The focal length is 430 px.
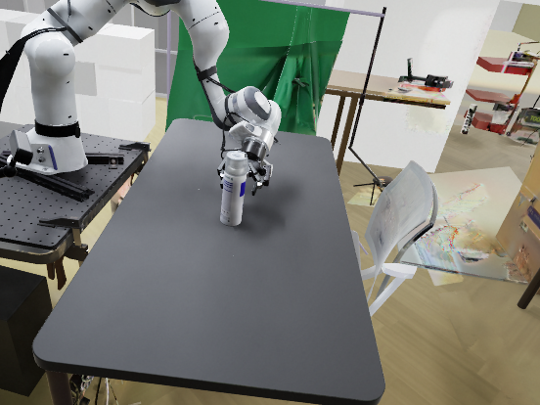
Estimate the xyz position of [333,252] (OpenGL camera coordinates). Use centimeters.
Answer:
(17.3, -13.8, -117.8)

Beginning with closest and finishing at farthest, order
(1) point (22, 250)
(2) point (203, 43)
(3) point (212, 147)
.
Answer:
(1) point (22, 250) → (2) point (203, 43) → (3) point (212, 147)

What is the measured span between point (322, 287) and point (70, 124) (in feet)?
2.714

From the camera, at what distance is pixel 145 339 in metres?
0.842

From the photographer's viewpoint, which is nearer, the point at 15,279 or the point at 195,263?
the point at 195,263

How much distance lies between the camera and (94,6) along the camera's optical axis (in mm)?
1092

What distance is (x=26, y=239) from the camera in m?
1.017

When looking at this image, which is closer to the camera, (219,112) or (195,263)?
(195,263)

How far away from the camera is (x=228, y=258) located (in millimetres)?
1095

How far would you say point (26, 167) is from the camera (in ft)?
4.009

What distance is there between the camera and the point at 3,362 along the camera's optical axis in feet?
4.492

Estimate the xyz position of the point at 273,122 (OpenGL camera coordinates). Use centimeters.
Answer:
(1.0, 24.2, -131.2)

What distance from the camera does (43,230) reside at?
3.460 feet

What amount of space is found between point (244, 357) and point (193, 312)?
15.7 centimetres

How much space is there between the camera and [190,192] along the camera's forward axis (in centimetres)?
135.1

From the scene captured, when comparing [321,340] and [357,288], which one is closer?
[321,340]

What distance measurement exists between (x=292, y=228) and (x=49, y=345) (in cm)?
69.5

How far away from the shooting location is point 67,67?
1061 millimetres

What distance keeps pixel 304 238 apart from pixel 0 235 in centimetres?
77.7

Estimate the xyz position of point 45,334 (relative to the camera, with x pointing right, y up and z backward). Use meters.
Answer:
(-0.439, -0.257, -0.820)

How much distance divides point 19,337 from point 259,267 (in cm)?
85.3

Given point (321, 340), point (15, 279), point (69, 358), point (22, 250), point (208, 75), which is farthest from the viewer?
point (15, 279)

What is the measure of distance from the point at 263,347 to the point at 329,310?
196mm
